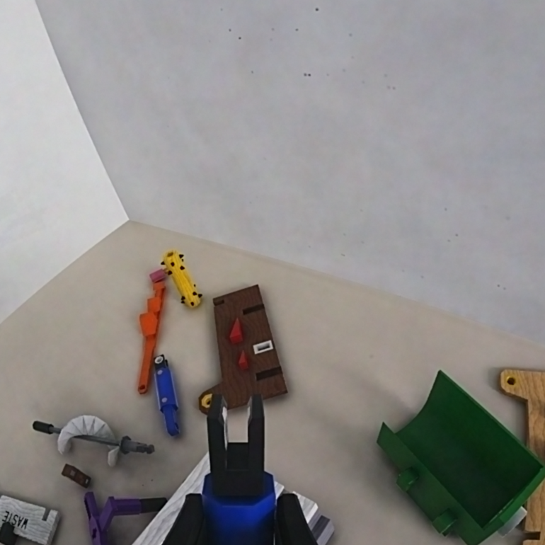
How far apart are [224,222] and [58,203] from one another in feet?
1.350

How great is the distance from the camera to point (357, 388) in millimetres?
363

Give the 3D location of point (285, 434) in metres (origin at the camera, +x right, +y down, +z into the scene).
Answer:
(0.014, 0.160, 0.341)

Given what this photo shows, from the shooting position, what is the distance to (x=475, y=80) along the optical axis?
0.791 feet

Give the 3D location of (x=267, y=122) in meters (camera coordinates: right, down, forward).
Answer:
(-0.004, -0.179, 0.412)

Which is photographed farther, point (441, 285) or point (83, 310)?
point (83, 310)

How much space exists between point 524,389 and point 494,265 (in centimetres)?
13.1

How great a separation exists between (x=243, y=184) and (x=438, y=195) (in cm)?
27.6

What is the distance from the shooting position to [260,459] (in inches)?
3.21

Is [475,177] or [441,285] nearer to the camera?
[475,177]

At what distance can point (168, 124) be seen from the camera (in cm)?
52.8

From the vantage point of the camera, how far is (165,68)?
1.476 ft

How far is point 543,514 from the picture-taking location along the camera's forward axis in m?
0.200

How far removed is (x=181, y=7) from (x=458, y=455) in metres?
0.565

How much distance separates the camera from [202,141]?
1.668 feet

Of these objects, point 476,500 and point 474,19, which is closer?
point 474,19

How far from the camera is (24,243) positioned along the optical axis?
0.666m
